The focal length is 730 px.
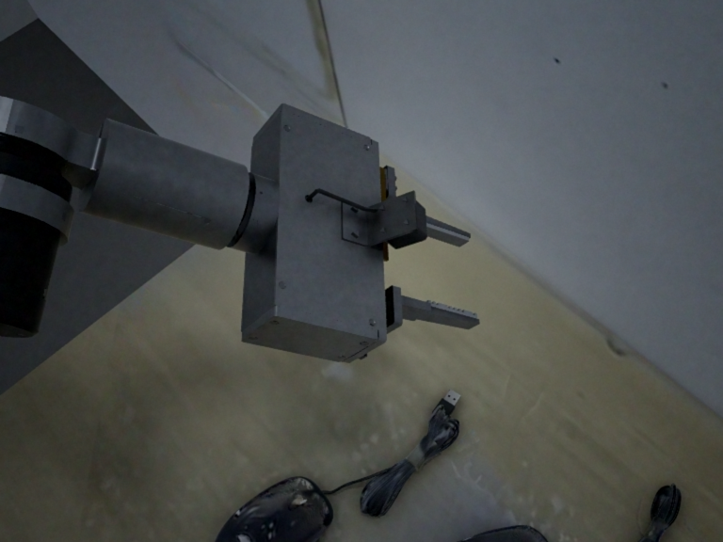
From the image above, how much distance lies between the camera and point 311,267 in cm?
41.6

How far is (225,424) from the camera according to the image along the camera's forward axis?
70.4 centimetres

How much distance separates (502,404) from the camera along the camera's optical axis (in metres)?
0.677

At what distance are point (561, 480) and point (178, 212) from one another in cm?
42.1

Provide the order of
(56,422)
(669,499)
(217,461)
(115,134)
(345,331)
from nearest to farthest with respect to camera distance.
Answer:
1. (115,134)
2. (345,331)
3. (669,499)
4. (217,461)
5. (56,422)

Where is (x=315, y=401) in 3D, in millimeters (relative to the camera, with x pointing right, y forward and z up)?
(-44, 704, -125)

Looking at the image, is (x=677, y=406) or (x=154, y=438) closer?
(x=677, y=406)

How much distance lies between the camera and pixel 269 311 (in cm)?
39.6

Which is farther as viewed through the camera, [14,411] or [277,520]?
[14,411]

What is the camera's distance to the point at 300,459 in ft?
2.218

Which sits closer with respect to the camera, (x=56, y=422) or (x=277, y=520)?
(x=277, y=520)

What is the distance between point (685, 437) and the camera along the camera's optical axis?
25.10 inches

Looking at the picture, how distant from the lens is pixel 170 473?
2.249ft

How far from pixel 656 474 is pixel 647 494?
20 mm

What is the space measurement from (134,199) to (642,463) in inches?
19.04

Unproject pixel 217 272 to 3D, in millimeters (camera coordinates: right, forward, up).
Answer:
(-156, 796, -2)

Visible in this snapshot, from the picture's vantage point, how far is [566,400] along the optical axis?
0.670 meters

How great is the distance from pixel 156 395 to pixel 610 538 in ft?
1.437

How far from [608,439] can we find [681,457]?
6.0cm

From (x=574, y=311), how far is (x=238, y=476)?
355 mm

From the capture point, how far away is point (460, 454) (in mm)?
658

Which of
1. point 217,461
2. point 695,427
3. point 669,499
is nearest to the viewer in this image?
point 669,499

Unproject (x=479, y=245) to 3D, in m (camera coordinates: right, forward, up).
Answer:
(0.123, 0.766, 0.027)
